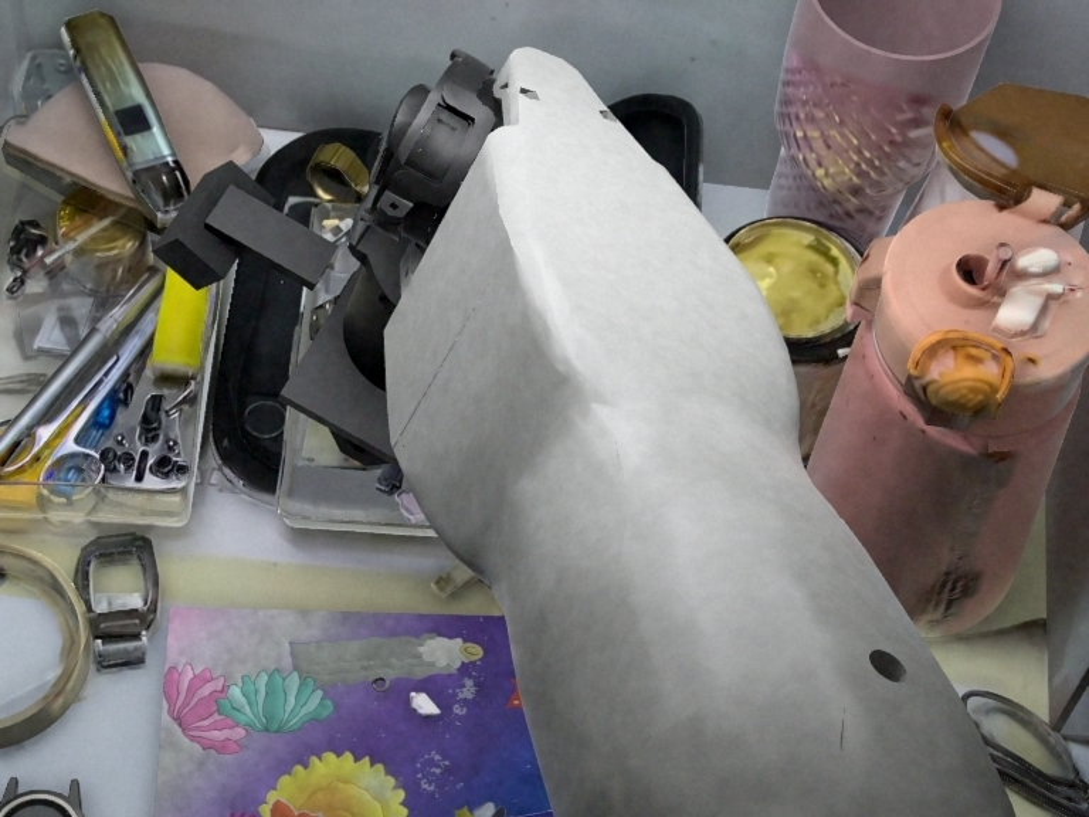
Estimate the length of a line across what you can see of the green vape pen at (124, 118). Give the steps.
Actual size ≈ 2.7 cm
Opposite edges: (102, 129), (155, 104)
Size in the image = √((155 − 102)² + (129 − 104)²) = 59 px
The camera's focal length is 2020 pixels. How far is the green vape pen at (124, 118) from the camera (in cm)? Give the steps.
Distance from the camera = focal length × actual size / size in the image = 2020 × 2.7 / 59 = 92.4 cm
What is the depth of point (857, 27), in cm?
87.1
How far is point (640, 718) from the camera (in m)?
0.47
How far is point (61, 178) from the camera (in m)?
0.91
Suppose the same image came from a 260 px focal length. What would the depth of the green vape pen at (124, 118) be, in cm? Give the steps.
Distance from the camera = focal length × actual size / size in the image = 260 × 2.7 / 59 = 11.9 cm
